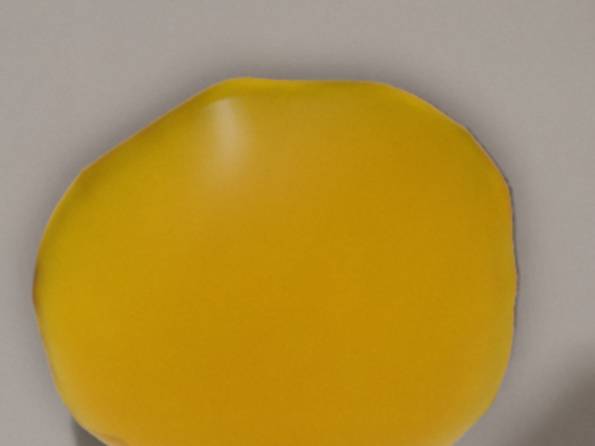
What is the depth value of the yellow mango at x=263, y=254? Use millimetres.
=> 125
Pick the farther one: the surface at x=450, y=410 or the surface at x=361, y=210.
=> surface at x=450, y=410
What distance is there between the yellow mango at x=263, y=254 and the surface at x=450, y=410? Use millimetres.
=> 43
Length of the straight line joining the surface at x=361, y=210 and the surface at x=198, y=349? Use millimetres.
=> 30
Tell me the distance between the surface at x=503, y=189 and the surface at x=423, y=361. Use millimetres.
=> 27
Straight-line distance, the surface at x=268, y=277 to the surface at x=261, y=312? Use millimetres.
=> 5
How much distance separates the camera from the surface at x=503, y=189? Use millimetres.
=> 132
